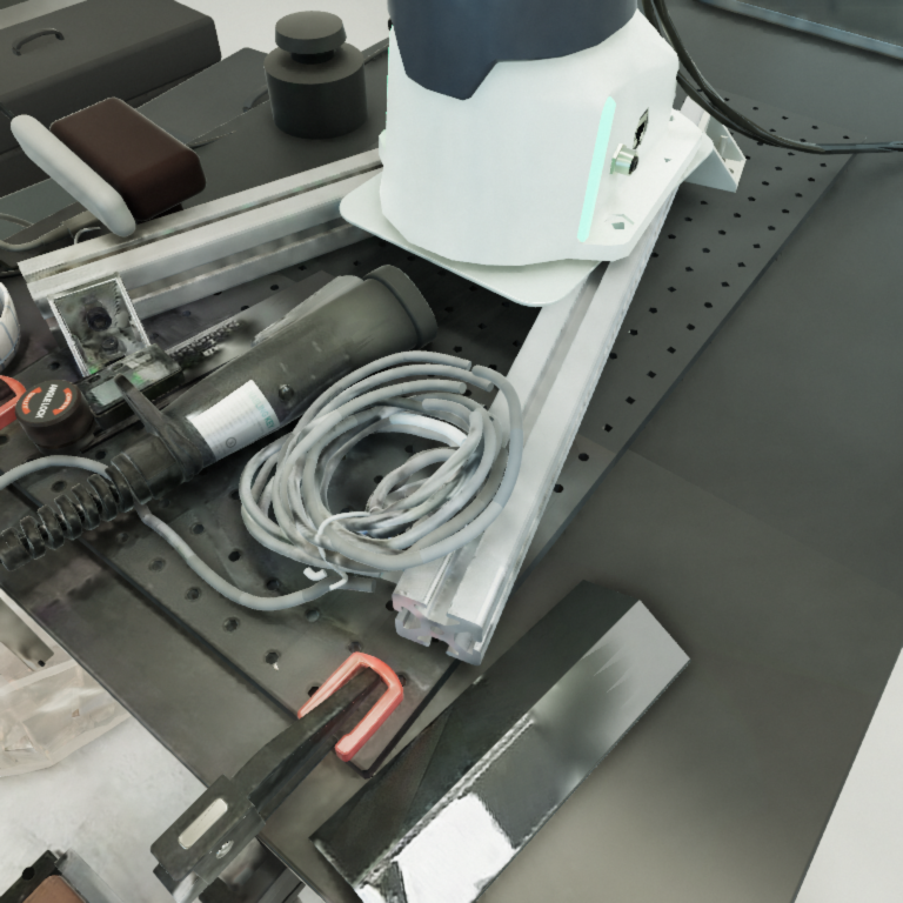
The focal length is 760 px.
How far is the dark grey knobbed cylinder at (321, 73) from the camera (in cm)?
59.1
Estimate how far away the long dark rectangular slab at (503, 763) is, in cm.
30.4
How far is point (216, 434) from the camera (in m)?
0.369
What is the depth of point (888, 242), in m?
0.536
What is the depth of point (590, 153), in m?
0.384
